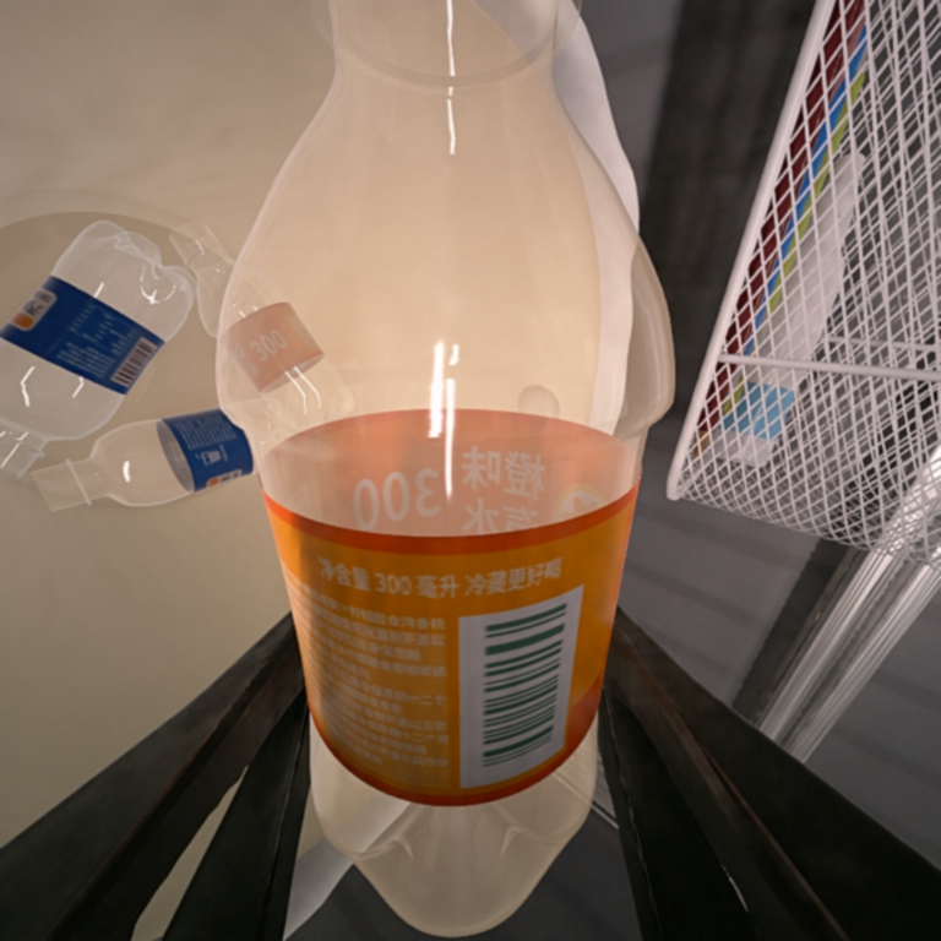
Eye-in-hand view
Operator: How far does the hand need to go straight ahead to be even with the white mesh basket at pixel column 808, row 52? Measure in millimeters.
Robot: The white mesh basket at pixel column 808, row 52: 82 millimetres.
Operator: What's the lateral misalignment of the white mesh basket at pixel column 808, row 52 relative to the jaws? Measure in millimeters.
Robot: Something like 96 millimetres right.
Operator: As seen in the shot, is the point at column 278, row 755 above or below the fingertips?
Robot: In the shot, the point at column 278, row 755 is below the fingertips.
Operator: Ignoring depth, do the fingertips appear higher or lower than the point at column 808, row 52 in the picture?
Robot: The fingertips are lower in the picture.
